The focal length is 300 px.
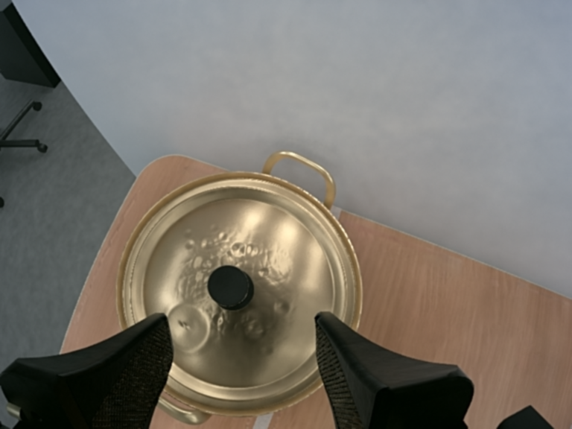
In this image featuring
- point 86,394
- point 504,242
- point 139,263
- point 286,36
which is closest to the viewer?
point 86,394

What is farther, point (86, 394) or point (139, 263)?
point (139, 263)

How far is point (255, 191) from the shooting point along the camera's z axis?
0.21m

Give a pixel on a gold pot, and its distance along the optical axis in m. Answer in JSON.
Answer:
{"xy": [331, 199], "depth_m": 0.203}

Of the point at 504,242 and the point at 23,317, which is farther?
the point at 23,317

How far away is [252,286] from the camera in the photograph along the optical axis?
7.11 inches

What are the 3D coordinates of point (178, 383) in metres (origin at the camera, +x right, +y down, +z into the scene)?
(-0.071, 0.111, 0.164)

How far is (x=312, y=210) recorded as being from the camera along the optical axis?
21.0 centimetres

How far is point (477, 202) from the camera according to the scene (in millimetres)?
189

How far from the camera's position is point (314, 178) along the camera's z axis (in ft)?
0.82

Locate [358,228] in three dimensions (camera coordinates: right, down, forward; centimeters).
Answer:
(7.0, 1.3, 28.1)

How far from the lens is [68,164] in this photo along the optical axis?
1091 millimetres

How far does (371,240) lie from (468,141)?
15.1cm

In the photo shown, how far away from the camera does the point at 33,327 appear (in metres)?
0.84

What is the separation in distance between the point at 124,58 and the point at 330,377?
23.4 centimetres

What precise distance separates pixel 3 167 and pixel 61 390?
72.21 inches

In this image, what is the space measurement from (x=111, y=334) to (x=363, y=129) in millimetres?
277

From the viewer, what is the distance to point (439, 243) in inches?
10.82
